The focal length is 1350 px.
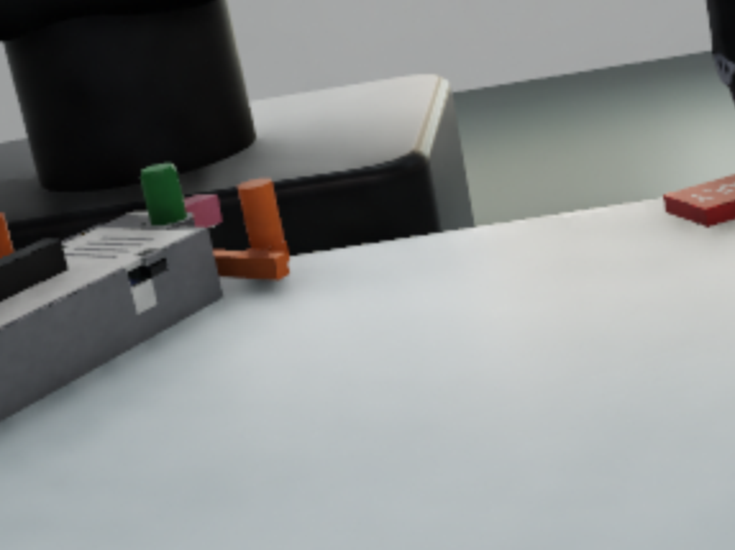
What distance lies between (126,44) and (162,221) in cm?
27.2

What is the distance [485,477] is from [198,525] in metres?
0.08

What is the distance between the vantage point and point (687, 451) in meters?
0.37

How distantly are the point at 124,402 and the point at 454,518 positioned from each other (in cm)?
16.6

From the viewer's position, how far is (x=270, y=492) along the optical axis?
0.40 metres

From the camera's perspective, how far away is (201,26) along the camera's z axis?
84.8cm

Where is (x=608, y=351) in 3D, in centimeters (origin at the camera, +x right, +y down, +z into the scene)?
(7.9, 2.5, 44.7)

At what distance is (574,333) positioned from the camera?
0.47 meters

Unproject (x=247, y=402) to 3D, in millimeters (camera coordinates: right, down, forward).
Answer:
(-41, 44, 463)

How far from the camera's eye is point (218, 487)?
1.327 ft

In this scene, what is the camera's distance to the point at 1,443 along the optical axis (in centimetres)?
46.9

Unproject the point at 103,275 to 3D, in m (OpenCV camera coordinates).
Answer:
(-0.103, 0.000, 0.528)

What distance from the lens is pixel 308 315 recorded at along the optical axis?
0.54 meters

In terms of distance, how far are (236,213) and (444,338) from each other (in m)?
0.32

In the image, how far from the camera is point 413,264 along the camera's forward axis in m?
0.57

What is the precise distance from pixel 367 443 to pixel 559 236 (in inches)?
7.53

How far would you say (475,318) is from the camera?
1.639ft
